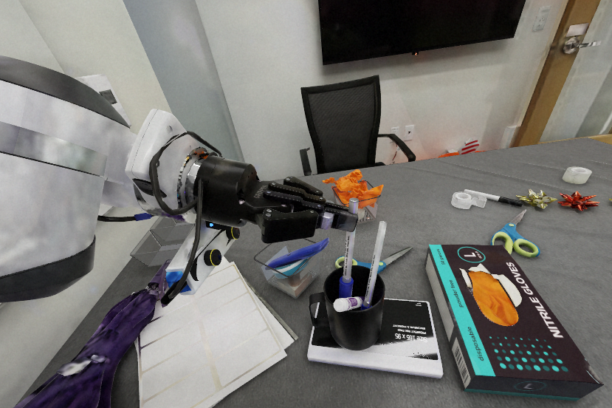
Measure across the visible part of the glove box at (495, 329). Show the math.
True span ≈ 15.9 cm
Endpoints: (453, 359), (541, 297)
Span in the image = √((541 - 453)² + (359 - 297)²) = 108 px
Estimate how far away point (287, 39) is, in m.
1.61
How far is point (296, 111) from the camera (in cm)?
187.1
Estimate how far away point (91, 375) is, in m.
0.35
